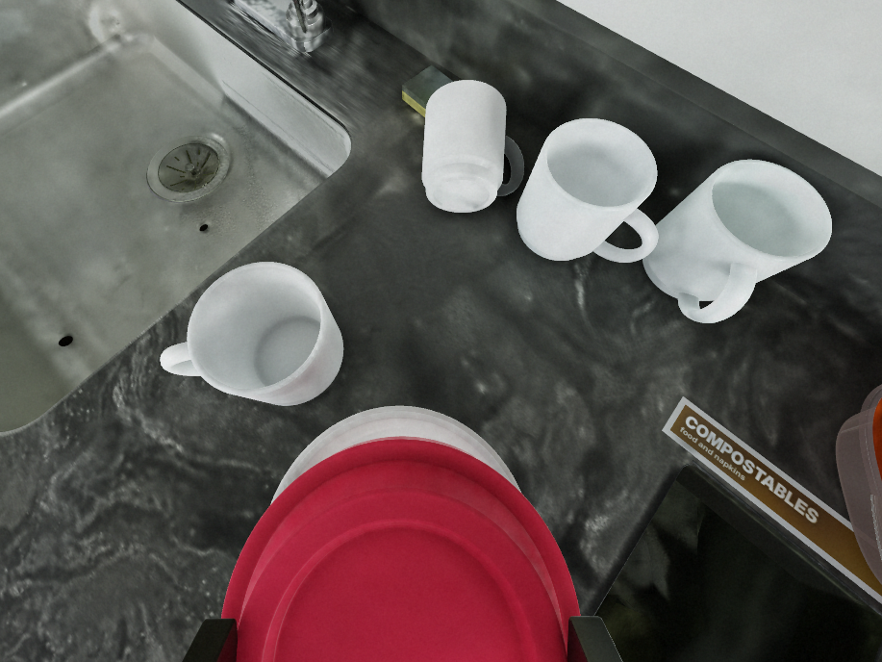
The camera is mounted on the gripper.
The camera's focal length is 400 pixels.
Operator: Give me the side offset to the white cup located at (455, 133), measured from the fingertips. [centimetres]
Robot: right 3.8
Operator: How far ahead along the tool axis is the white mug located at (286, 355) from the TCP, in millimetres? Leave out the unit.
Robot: 207
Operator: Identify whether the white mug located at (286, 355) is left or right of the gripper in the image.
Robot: left
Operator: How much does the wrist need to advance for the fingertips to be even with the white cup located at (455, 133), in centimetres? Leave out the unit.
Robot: 23.0
